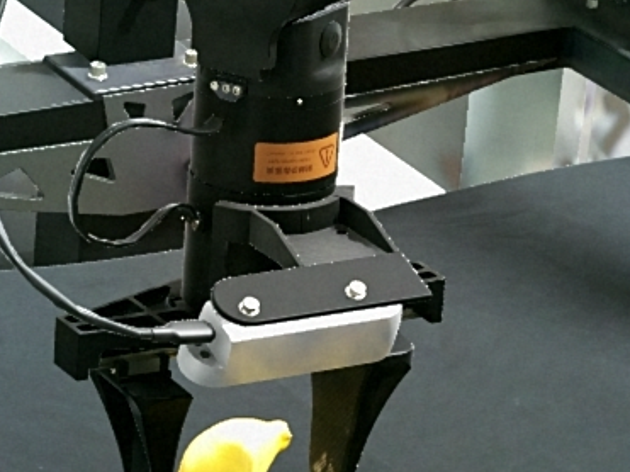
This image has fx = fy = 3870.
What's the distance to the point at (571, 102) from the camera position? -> 3.02 meters.
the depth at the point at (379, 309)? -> 1.42 meters.
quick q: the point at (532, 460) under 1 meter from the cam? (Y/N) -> N.
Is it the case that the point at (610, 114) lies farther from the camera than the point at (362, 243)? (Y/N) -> Y.
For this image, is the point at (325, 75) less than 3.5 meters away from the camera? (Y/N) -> Y.
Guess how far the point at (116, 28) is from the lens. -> 1.91 meters.
